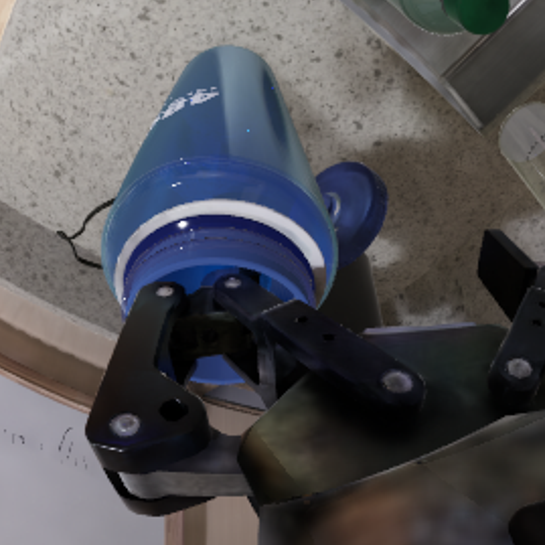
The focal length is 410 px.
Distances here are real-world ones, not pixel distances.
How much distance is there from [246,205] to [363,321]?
1.027 feet

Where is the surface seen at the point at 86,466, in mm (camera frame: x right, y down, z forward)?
(-200, 218, 380)

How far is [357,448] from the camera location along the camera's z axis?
6.7 centimetres

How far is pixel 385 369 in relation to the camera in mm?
76

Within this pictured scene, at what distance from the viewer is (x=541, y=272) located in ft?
0.357

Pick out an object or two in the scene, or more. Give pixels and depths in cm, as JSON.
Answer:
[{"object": "clear bottle", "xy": [527, 140], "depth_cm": 32.8}, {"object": "blue water bottle", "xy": [177, 189], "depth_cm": 12.5}]

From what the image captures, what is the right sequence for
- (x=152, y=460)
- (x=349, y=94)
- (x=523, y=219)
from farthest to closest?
(x=523, y=219) → (x=349, y=94) → (x=152, y=460)

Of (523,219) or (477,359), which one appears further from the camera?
(523,219)

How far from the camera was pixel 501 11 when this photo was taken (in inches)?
7.72

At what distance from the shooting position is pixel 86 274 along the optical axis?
0.497m

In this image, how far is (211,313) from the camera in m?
0.112

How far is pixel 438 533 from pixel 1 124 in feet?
1.636

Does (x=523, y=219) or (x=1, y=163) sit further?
(x=523, y=219)

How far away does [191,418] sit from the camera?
2.83 inches

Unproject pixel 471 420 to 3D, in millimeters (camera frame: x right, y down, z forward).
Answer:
(36, 30, 69)

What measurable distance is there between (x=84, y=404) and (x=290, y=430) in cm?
41.0

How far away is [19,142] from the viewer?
0.387 meters

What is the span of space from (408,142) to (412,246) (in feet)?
0.540
